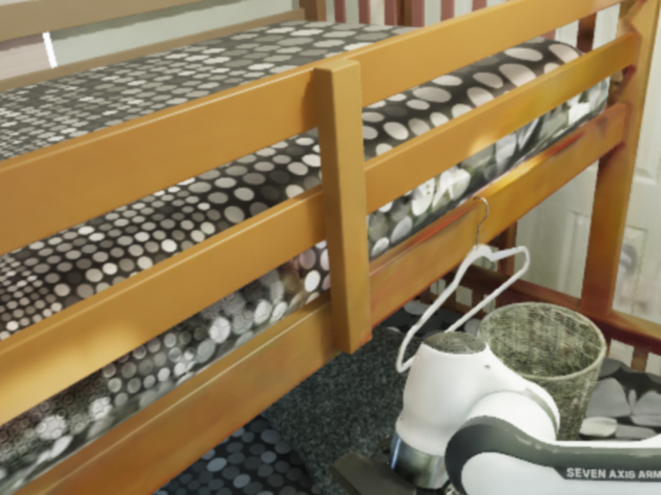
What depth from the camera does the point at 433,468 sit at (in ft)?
2.543

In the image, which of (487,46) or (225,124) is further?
(487,46)

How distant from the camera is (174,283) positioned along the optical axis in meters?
0.681

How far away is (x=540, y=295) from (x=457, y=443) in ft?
4.374

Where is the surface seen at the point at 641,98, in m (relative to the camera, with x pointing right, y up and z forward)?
(0.708, 0.338, 1.535)

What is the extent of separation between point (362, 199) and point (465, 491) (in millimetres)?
359

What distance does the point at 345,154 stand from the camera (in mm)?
784

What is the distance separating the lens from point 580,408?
1514 millimetres

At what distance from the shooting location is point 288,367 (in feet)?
2.825

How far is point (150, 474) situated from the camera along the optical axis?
727 mm

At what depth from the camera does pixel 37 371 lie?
591mm

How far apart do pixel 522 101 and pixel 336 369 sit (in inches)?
33.40

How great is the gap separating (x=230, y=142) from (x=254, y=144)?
3.4cm

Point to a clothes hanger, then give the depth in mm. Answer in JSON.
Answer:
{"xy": [483, 252], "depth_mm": 1189}

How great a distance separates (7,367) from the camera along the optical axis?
568 mm

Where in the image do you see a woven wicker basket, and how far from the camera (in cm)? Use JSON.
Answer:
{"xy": [589, 373], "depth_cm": 142.7}

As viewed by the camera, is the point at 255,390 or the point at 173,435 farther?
the point at 255,390

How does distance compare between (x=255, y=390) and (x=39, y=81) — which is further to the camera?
(x=39, y=81)

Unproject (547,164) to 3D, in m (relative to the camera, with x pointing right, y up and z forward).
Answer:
(0.421, 0.161, 1.306)
